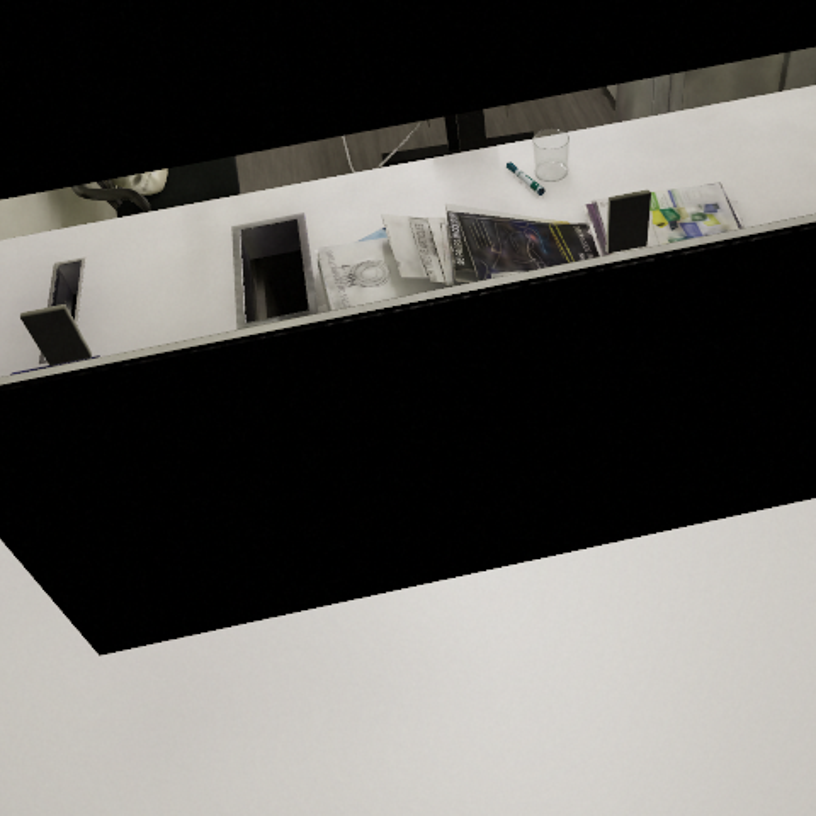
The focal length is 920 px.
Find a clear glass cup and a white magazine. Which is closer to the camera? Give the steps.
Clear glass cup: pixel (553, 143), depth ~ 209.3 cm
White magazine: pixel (424, 237), depth ~ 185.5 cm
Depths: 185.5 < 209.3
Closer to the camera: white magazine
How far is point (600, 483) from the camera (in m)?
2.24
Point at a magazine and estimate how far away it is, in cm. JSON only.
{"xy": [437, 237], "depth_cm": 184.3}
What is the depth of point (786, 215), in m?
1.94
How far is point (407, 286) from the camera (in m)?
1.80
